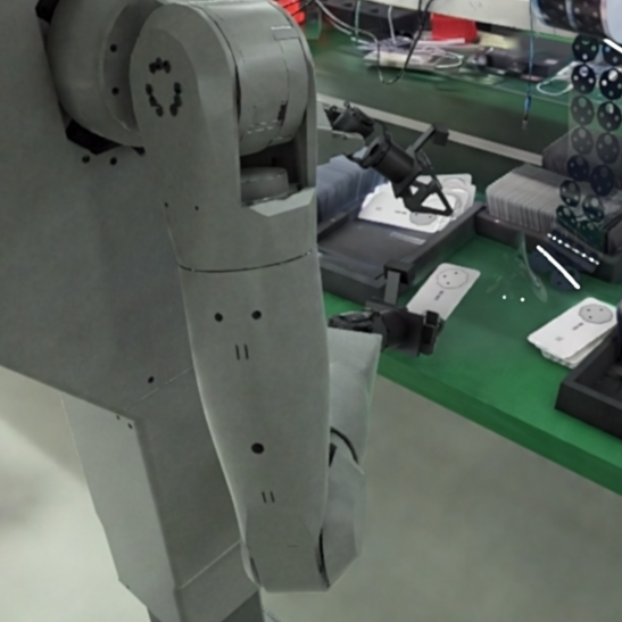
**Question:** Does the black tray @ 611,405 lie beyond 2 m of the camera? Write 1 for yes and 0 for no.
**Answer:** 0

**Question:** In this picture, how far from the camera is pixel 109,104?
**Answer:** Looks like 0.695 m.

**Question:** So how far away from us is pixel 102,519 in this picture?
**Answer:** 1.168 m or so.

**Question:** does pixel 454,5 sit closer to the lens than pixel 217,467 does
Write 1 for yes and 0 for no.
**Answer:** 0

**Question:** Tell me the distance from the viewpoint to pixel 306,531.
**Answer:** The camera is 0.761 m from pixel 306,531.

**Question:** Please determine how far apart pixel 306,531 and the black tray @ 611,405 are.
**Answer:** About 0.615 m.

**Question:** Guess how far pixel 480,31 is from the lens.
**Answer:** About 2.591 m from the camera.

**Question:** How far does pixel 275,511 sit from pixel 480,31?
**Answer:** ~2.173 m

